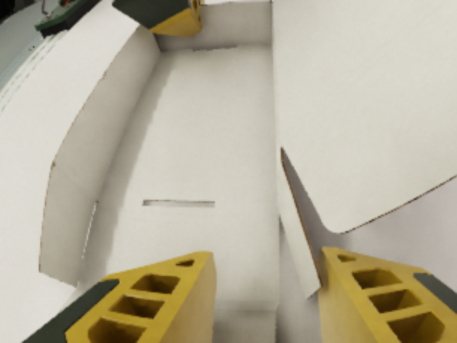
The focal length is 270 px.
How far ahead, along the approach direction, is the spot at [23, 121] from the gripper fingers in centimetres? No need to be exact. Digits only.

11

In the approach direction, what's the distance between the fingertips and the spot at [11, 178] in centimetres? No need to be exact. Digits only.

6

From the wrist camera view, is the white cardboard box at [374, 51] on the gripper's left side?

no

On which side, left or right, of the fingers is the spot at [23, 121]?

left

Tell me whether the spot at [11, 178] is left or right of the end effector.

left

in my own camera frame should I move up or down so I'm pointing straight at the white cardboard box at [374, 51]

up

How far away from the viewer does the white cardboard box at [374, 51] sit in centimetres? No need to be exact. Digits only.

7

